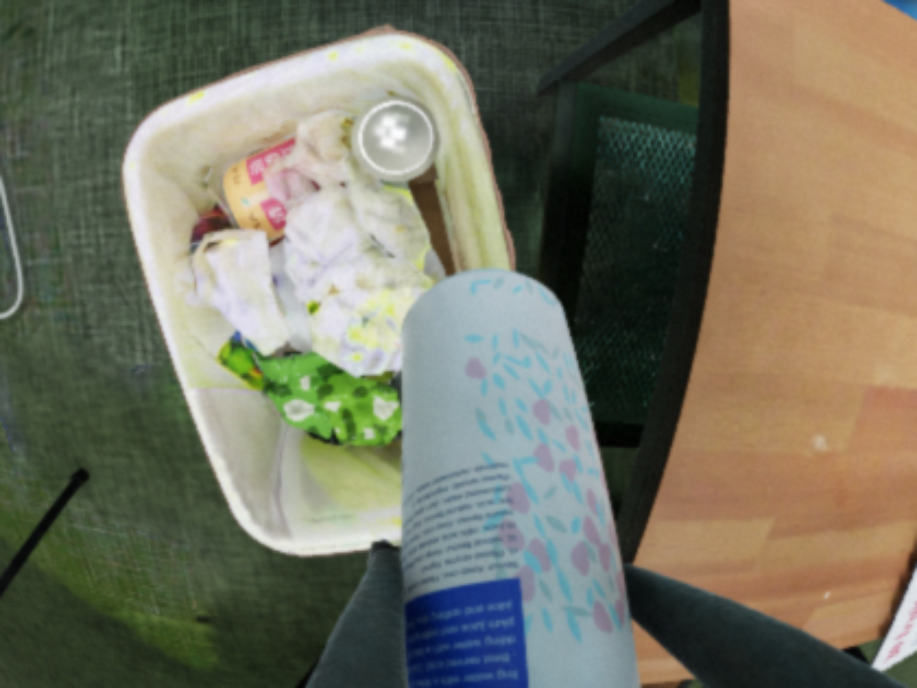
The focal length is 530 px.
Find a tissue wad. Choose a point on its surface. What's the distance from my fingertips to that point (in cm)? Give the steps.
Where the fingertips would meet: at (506, 588), depth: about 12.9 cm
Tissue wad: at (225, 254), depth: about 34.2 cm
Ahead = object depth - fingertip depth = 34.2 - 12.9 = 21.3 cm
Right of the fingertips: about -14.5 cm
Down from the fingertips: about -11.9 cm
Straight-line distance = sqrt(ahead^2 + right^2 + down^2) = sqrt(21.3^2 + (-14.5)^2 + (-11.9)^2) = 28.4 cm
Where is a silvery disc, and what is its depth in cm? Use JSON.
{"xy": [398, 143], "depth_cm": 34.2}
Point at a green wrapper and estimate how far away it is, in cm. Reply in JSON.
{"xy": [304, 381], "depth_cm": 41.9}
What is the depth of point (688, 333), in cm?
23.5
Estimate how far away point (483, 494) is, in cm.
11.4
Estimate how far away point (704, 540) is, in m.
0.256
